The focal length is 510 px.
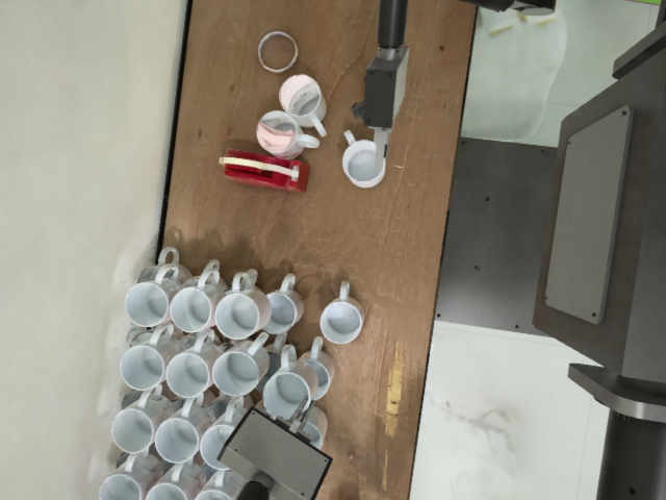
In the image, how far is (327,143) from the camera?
42.80 inches

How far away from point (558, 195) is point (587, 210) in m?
0.126

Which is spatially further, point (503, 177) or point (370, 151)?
point (503, 177)

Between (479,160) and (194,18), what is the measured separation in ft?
2.587

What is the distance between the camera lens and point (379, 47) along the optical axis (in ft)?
2.496

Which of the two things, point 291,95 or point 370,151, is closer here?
point 291,95

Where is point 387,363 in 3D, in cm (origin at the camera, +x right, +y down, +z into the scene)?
(11.6, 24.0, 108.2)

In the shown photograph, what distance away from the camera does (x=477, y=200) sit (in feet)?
4.504

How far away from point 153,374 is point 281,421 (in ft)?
1.133

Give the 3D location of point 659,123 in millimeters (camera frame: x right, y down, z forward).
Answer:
(288, -112, 450)

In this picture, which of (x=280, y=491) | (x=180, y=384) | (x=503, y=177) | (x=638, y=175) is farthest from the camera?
(x=503, y=177)

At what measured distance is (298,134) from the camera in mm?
1005

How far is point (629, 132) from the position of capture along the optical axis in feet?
1.652

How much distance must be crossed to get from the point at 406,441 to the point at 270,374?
32.2 cm

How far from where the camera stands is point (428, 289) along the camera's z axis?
107.0 centimetres

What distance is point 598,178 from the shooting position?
0.556 meters

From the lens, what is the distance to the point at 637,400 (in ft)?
1.568

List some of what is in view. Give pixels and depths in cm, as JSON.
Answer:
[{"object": "red tape dispenser", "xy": [259, 172], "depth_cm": 104.6}, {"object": "mug", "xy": [134, 368], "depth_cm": 98.3}]
